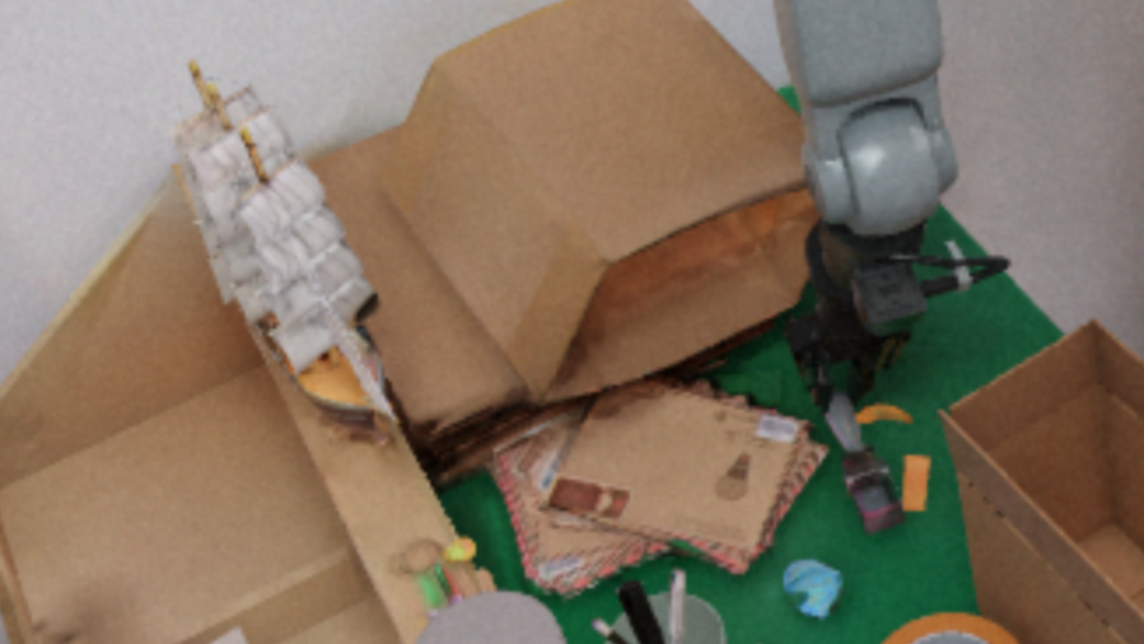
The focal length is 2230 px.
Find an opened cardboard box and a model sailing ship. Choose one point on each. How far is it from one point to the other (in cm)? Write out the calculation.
Opened cardboard box: at (645, 225), depth ≈ 160.6 cm
Model sailing ship: at (232, 148), depth ≈ 144.5 cm
Gap in the image plane ≈ 27.1 cm
Depth gap = 160.6 - 144.5 = 16.1 cm
Total distance = √(gap in the image plane² + depth gap²) = √(27.1² + 16.1²) = 31.5 cm
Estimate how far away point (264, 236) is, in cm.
140.5
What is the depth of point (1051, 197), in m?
2.34
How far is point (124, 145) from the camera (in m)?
1.80
